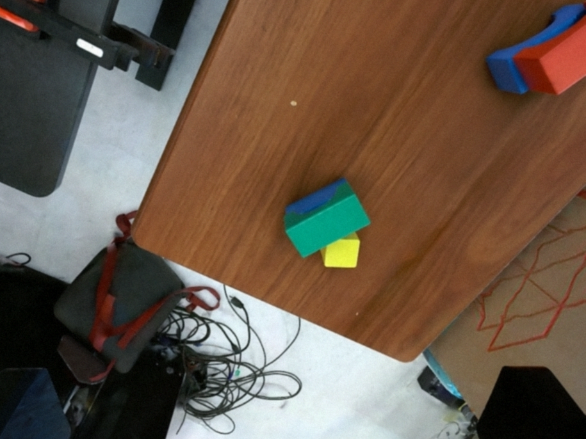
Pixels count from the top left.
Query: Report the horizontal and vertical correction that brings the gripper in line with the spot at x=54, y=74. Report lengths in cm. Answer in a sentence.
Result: The lateral and vertical move bringing the gripper in line with the spot at x=54, y=74 is 17.0 cm to the left and 2.0 cm up.
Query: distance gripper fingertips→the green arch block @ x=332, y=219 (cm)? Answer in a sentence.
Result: Measured from the fingertips, the green arch block @ x=332, y=219 is 20.8 cm away.
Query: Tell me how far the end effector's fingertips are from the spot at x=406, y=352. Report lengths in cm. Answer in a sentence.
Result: The straight-line distance between the gripper tips and the spot at x=406, y=352 is 38.9 cm.
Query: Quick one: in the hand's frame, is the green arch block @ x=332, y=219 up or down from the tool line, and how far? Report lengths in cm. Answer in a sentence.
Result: The up/down offset of the green arch block @ x=332, y=219 from the tool axis, in the gripper frame, is 7.2 cm down.
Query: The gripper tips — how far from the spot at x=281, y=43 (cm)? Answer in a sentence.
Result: The spot at x=281, y=43 lies roughly 25.9 cm from the fingertips.
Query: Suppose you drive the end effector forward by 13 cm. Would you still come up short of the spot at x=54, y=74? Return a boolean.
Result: True
